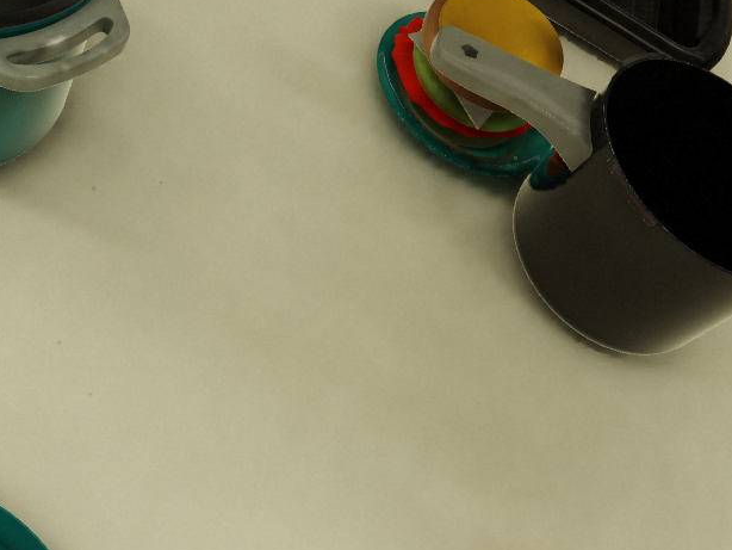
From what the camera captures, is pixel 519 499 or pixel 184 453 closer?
pixel 184 453

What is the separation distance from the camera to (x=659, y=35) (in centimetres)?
51.9

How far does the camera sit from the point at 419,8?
0.49 meters

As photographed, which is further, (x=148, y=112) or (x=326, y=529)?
(x=148, y=112)

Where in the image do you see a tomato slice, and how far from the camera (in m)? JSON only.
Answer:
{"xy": [402, 42], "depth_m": 0.443}

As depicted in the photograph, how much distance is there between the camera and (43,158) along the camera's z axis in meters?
0.35

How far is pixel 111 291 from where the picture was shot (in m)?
0.34

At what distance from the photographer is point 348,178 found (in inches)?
16.29

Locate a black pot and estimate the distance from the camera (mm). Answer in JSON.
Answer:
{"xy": [650, 155], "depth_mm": 464}

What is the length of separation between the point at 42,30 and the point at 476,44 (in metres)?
0.17

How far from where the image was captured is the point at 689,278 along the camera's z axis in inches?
14.41

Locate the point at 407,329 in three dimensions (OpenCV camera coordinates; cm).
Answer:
(1.7, 2.3, 38.6)

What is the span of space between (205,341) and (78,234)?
6.1 centimetres

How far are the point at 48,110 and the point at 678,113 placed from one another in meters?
0.28

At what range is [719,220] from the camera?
0.46 metres

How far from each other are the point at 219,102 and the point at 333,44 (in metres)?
0.08

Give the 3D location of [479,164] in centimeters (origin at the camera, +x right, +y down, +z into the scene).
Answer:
(5.3, -5.2, 43.6)

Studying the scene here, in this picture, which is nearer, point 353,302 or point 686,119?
point 353,302

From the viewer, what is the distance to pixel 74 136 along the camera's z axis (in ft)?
1.20
